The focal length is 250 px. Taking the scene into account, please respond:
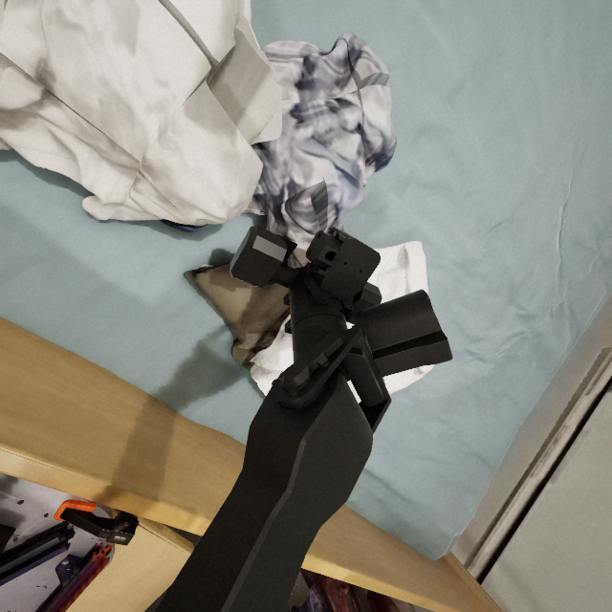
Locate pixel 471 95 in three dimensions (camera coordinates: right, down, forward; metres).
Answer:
(0.336, -0.427, 0.512)

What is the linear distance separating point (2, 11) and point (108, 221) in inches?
6.87

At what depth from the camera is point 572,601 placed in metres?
0.91

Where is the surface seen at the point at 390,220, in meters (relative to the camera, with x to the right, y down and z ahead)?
(0.166, -0.167, 0.495)

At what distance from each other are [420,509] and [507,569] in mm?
853

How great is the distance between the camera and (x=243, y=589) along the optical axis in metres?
0.10

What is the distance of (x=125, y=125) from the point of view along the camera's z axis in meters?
0.20

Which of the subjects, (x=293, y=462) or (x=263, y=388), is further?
(x=263, y=388)

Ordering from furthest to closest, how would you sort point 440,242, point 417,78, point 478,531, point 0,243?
point 478,531
point 440,242
point 417,78
point 0,243

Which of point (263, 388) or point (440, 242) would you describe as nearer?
point (263, 388)

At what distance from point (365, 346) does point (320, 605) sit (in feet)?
4.19

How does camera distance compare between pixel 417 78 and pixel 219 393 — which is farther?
pixel 417 78

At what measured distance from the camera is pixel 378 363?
191 mm

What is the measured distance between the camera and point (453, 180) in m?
0.53

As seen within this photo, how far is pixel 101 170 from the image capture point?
24.6 centimetres

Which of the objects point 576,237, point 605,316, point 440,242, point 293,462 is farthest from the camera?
point 605,316

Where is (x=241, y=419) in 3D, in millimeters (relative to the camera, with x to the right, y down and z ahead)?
(-114, 200, 446)

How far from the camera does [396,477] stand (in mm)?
612

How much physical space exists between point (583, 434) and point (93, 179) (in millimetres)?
1861

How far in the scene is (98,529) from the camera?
0.34 metres

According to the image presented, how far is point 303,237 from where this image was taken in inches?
12.92

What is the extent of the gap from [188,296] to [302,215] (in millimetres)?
201

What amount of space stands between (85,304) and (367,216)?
452mm
